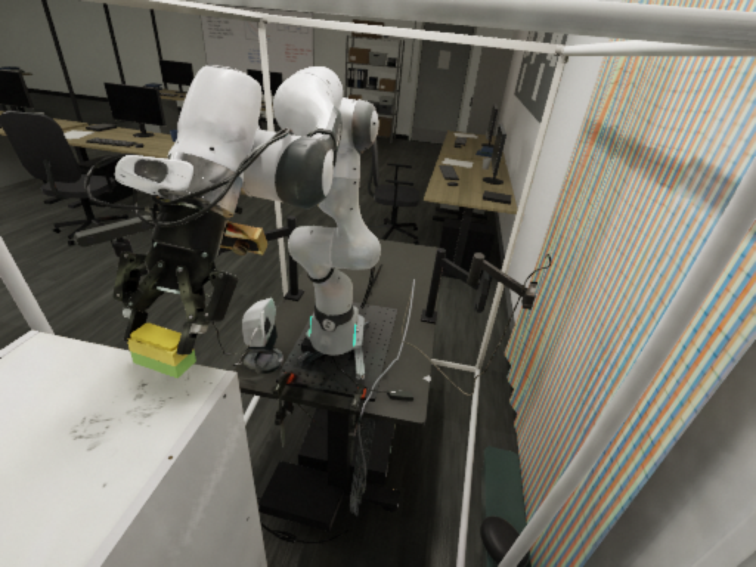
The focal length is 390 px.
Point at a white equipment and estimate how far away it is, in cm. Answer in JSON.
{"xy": [259, 341], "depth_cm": 115.6}
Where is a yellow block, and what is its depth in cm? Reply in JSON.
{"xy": [164, 343], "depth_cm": 44.8}
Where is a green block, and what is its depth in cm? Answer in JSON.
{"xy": [180, 371], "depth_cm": 46.4}
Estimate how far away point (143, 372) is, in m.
0.506
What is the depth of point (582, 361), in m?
1.358
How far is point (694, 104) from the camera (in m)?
0.968
